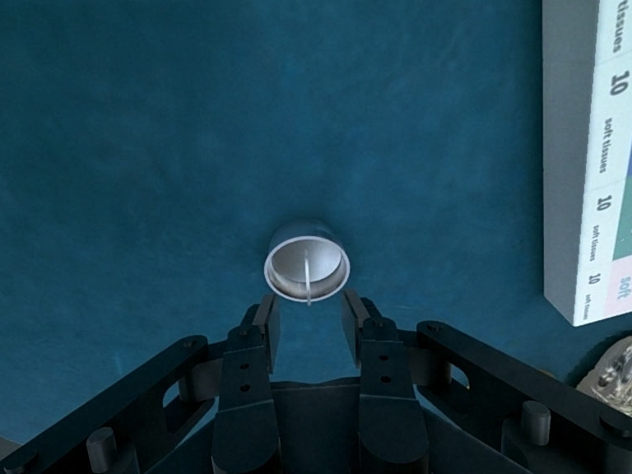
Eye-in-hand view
From the look of it, the spot at pixel x=154, y=184 is 0.159 m from the camera.
From the camera, the round silver metal container seen at x=314, y=248 is more distant than the spot at pixel x=503, y=360 by 0.097 m.
From where the picture was taken, the spot at pixel x=397, y=368 is about 0.075 m away.
